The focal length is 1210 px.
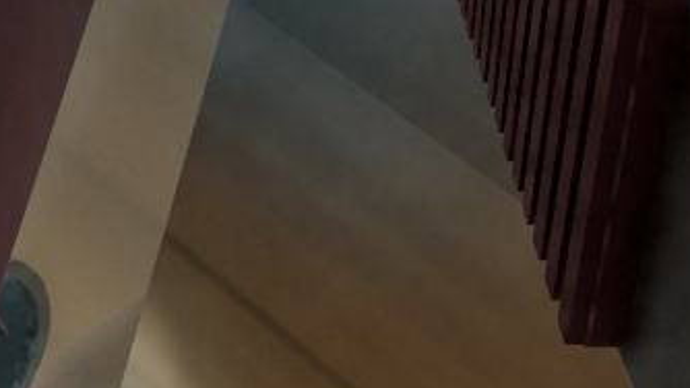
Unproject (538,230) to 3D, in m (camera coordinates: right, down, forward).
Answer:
(0.012, 0.002, 0.077)

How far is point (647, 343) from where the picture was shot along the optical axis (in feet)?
0.21

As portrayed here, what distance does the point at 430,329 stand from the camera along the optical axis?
44.2cm

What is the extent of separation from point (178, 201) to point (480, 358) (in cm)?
13.8

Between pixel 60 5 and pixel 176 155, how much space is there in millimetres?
251

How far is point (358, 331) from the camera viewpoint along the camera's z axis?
456 millimetres

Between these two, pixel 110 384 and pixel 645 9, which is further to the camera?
pixel 110 384

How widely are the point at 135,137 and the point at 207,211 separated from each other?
0.547ft

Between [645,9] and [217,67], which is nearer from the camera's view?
[645,9]

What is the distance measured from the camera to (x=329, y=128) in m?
0.45

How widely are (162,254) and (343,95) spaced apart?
0.11 m

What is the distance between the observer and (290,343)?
1.545 feet

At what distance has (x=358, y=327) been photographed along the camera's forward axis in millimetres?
456

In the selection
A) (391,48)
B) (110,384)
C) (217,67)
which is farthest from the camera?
(217,67)

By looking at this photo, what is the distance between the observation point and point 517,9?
8.5 centimetres

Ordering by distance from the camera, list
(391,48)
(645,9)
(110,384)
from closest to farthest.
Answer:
1. (645,9)
2. (110,384)
3. (391,48)

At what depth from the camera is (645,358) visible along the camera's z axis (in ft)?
0.21

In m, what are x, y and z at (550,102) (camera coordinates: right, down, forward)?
(0.013, -0.006, 0.075)

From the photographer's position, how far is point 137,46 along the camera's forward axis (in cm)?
28.9

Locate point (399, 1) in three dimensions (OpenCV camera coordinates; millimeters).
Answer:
(19, -69, 431)

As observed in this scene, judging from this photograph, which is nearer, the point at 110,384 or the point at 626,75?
the point at 626,75

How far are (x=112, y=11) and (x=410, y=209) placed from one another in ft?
0.63
